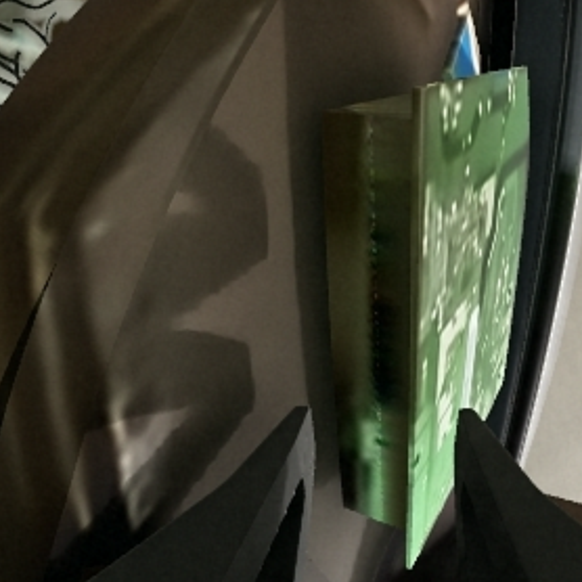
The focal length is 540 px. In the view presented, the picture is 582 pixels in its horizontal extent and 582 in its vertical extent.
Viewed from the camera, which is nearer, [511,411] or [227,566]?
[227,566]

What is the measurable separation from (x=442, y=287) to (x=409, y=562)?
0.307ft

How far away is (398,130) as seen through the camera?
102 mm

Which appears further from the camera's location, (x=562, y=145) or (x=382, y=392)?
(x=562, y=145)

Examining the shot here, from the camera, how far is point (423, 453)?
135 mm

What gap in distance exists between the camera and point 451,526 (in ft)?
0.693

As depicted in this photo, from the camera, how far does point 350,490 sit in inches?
6.60

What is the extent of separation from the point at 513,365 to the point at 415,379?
144 millimetres

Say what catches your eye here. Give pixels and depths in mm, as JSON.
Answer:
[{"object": "green circuit board", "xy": [457, 241], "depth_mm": 122}]

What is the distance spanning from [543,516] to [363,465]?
0.100 metres

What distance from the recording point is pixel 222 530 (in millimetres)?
64

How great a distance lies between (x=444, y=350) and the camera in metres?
0.131

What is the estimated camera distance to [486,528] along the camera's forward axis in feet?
0.231

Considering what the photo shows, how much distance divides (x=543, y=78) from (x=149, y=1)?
13.9 centimetres

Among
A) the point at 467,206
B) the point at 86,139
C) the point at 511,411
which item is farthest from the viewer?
the point at 511,411

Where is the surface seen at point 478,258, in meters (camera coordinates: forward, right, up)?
(0.144, 0.052, 0.009)

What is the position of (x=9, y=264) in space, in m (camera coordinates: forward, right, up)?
(0.097, -0.056, 0.005)

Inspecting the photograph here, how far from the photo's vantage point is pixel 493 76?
0.124m
